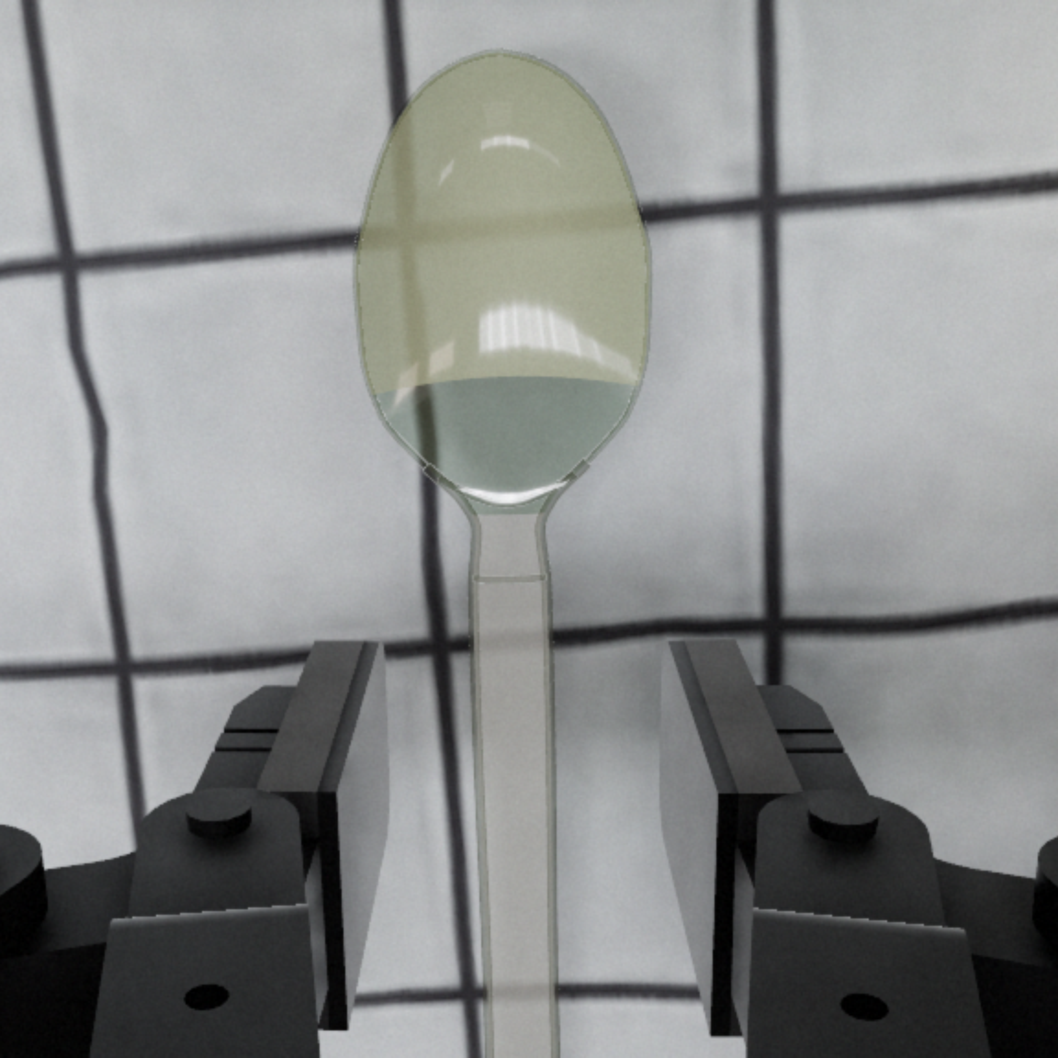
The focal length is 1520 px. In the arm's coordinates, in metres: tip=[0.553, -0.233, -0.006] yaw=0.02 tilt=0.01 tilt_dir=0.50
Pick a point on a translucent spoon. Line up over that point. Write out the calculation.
Translucent spoon: at (487, 318)
Where the gripper would land: (520, 684)
Gap right in the image ≈ -0.003 m
Gap up in the image ≈ 0.040 m
Image right, in the arm's axes = (cos(yaw), sin(yaw)) = (cos(0.02), sin(0.02)) = (1.000, 0.020)
Image up, in the arm's axes = (-sin(yaw), cos(yaw)) = (-0.020, 1.000)
Move = gap right × image right + gap up × image up = -0.003 × (1.000, 0.020) + 0.040 × (-0.020, 1.000) = (-0.004, 0.040) m
Target = tip + move = (0.553, -0.233) + (-0.004, 0.040) = (0.549, -0.193) m
Distance to move = √((-0.004)² + 0.040²) = 0.040 m
Lined up to begin with (within 0.02 m)? 0.040 ≥ 0.02, so no
